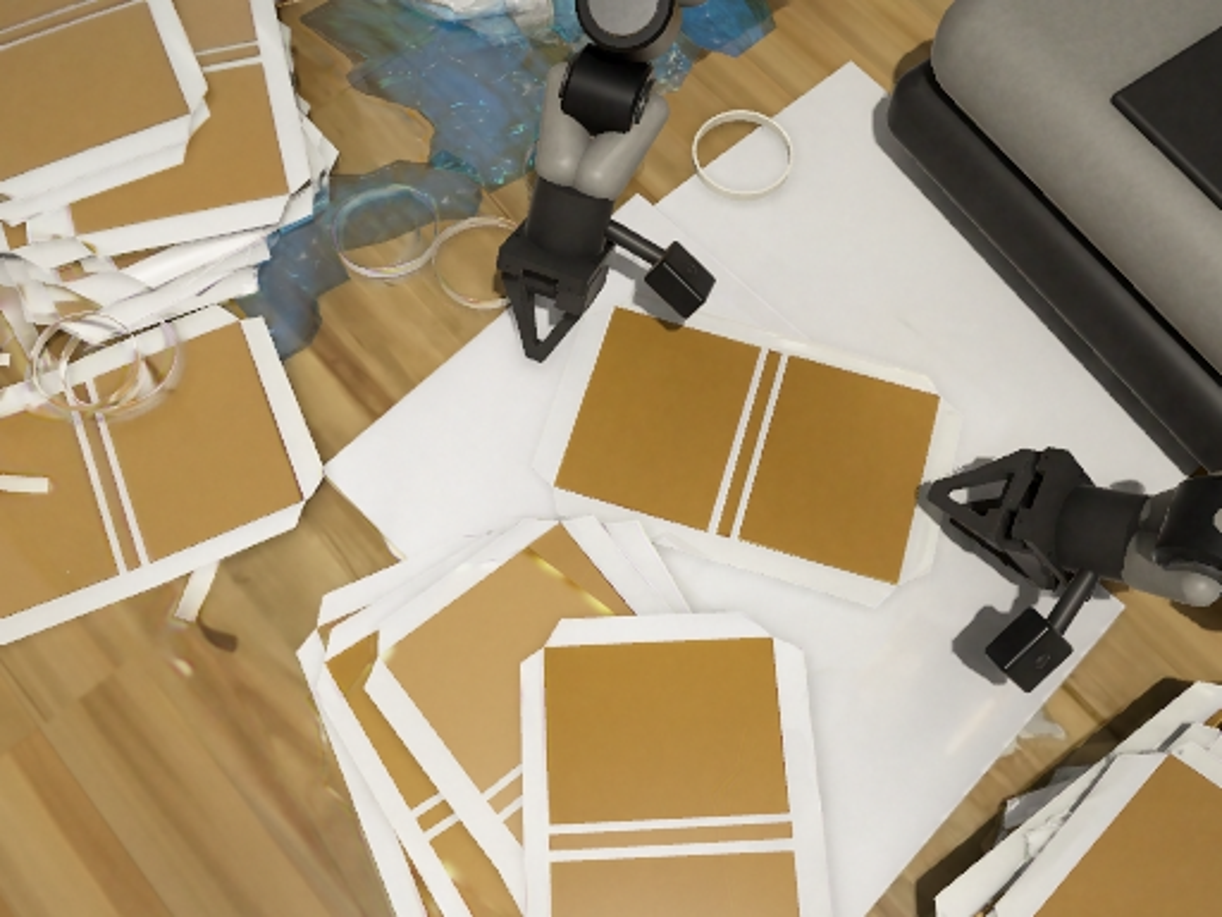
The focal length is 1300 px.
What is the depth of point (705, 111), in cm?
108.0
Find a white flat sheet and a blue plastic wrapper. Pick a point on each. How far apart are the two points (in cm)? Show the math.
White flat sheet: pixel (640, 548), depth ≈ 91.6 cm
Blue plastic wrapper: pixel (297, 263), depth ≈ 100.7 cm
Gap across the image ≈ 33.9 cm
Depth gap = 100.7 - 91.6 = 9.1 cm
Distance = sqrt(gap across the image^2 + depth gap^2) = sqrt(33.9^2 + 9.1^2) = 35.1 cm
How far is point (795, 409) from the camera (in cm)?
96.8
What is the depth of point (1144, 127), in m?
0.843
